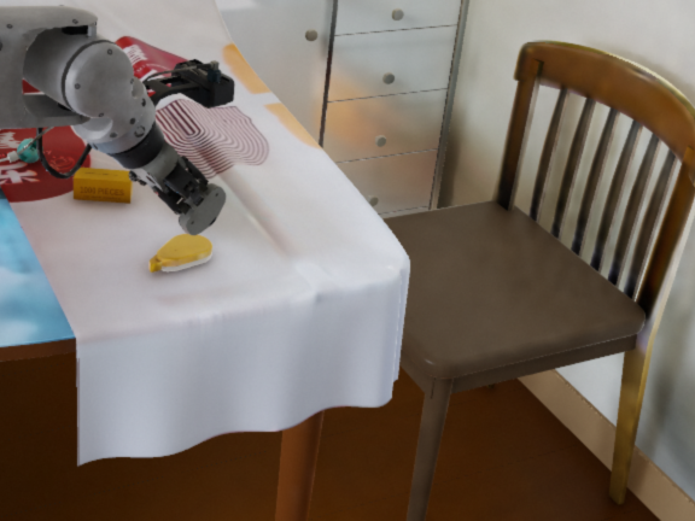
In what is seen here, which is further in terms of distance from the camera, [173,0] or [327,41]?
[327,41]

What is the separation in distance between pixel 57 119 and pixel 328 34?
1.222 m

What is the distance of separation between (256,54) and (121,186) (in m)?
0.852

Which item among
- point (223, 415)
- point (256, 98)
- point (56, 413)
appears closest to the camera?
point (223, 415)

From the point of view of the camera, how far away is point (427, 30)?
8.070 feet

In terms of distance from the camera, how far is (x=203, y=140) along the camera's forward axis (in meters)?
1.663

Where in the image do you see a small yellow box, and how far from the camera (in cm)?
(101, 180), 150.4 cm

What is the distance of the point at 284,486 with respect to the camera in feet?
5.531

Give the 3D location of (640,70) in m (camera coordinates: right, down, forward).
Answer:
(0.471, -0.306, 2.040)

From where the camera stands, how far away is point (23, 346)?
1260 mm

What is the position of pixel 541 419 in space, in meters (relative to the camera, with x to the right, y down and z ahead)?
(0.378, 0.309, 2.468)

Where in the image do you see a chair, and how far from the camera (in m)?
[524, 281], 2.084 m

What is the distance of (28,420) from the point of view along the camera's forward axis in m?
2.301

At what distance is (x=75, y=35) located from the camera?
1.173 metres

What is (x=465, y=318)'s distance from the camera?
1.966 metres

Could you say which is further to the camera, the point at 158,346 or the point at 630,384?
the point at 630,384

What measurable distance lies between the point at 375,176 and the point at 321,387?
46.42 inches

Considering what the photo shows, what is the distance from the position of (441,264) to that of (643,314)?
337 millimetres

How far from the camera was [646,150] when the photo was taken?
2.047 m
